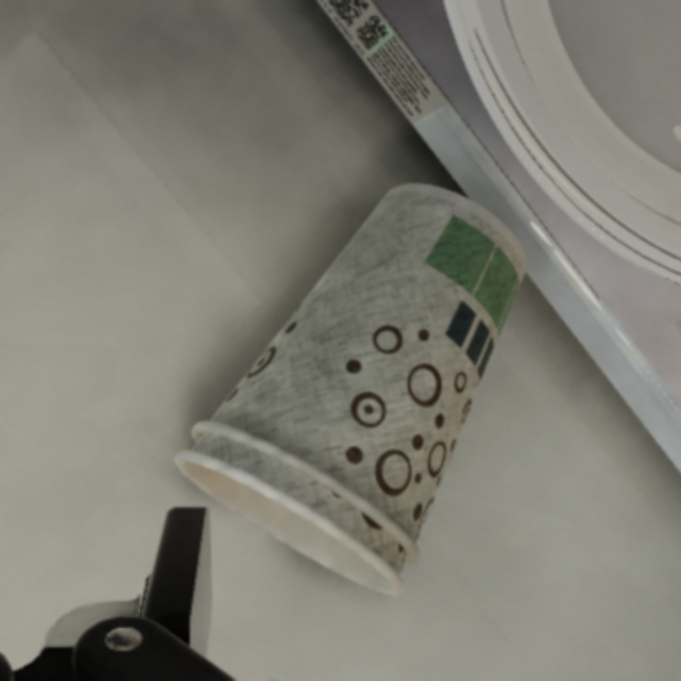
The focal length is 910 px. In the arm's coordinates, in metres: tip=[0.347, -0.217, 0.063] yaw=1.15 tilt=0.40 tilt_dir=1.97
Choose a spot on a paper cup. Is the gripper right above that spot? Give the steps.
Paper cup: at (286, 497)
Spot straight below the gripper: (273, 465)
Error right in the image ≈ 0.001 m
Error up in the image ≈ -0.009 m
Image right, in the arm's axes = (cos(yaw), sin(yaw)) = (cos(1.15), sin(1.15)) = (0.408, 0.913)
Image up, in the arm's axes = (-sin(yaw), cos(yaw)) = (-0.913, 0.408)
Move = error right * image right + error up * image up = 0.001 * (0.408, 0.913) + (-0.009) * (-0.913, 0.408) = (0.009, -0.003) m
New position = tip + move = (0.347, -0.217) + (0.009, -0.003) = (0.356, -0.220) m
Length of the move = sqrt(0.009^2 + (-0.003)^2) = 0.009 m
Lined up (within 0.02 m)? 0.009 < 0.02, so yes
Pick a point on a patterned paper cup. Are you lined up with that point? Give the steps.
Patterned paper cup: at (375, 344)
Spot straight below the gripper: (273, 465)
Error right in the image ≈ 0.034 m
Error up in the image ≈ 0.037 m
Image right, in the arm's axes = (cos(yaw), sin(yaw)) = (cos(1.15), sin(1.15)) = (0.408, 0.913)
Image up, in the arm's axes = (-sin(yaw), cos(yaw)) = (-0.913, 0.408)
Move = error right * image right + error up * image up = 0.034 * (0.408, 0.913) + 0.037 * (-0.913, 0.408) = (-0.020, 0.046) m
New position = tip + move = (0.347, -0.217) + (-0.020, 0.046) = (0.327, -0.171) m
Length of the move = sqrt((-0.020)^2 + 0.046^2) = 0.050 m
Lined up (within 0.02 m)? 0.050 >= 0.02, so no
